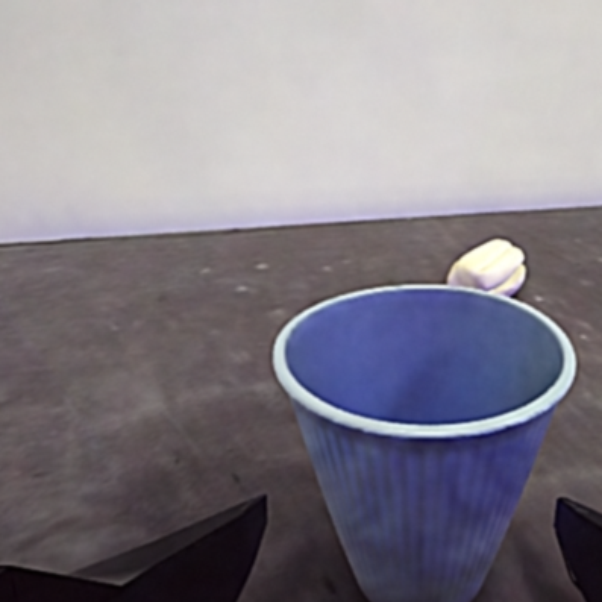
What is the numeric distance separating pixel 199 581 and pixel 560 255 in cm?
52.9

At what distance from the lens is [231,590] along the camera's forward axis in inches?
3.95

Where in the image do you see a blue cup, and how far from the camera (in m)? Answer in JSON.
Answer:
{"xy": [407, 501], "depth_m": 0.092}

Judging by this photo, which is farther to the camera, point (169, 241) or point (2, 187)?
point (2, 187)

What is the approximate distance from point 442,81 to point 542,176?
0.732 feet

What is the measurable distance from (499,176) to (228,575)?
0.73 m

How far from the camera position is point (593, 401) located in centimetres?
22.3

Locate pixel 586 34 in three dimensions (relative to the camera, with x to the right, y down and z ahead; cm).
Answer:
(42.4, -37.9, 61.2)

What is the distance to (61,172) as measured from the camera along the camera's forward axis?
717 millimetres

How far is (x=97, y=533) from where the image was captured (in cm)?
20.4

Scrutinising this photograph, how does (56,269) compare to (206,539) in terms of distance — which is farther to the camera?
(56,269)

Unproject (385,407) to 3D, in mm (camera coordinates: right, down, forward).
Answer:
(37, 45, 164)

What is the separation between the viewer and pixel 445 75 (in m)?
0.64

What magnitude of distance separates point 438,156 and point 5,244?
0.63 metres

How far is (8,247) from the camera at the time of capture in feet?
2.35

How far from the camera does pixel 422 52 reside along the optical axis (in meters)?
0.64

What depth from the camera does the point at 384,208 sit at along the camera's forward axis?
712 millimetres

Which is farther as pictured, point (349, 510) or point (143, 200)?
point (143, 200)
